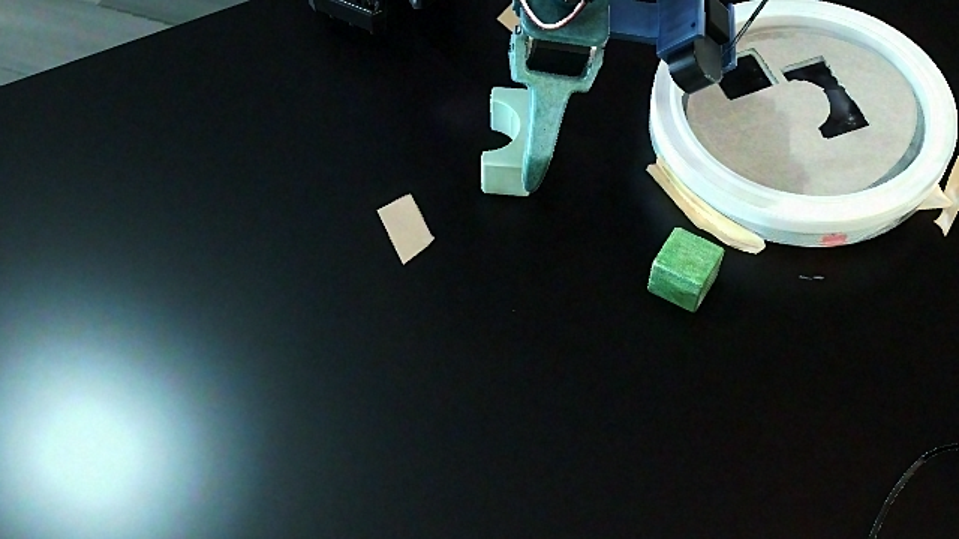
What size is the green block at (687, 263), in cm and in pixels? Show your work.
Real size ≈ 3.9 cm
Opposite edges: (669, 300), (701, 236)
Size in pixels = √((701 − 669)² + (300 − 236)²) = 72 px
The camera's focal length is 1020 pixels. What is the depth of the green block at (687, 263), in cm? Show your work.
Distance = focal length × real size ÷ size in pixels = 1020 × 3.9 ÷ 72 = 55.2 cm
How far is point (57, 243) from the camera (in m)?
0.596
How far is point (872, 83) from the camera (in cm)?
62.1
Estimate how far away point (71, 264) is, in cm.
58.8
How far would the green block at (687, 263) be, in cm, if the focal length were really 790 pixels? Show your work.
Distance = focal length × real size ÷ size in pixels = 790 × 3.9 ÷ 72 = 42.8 cm
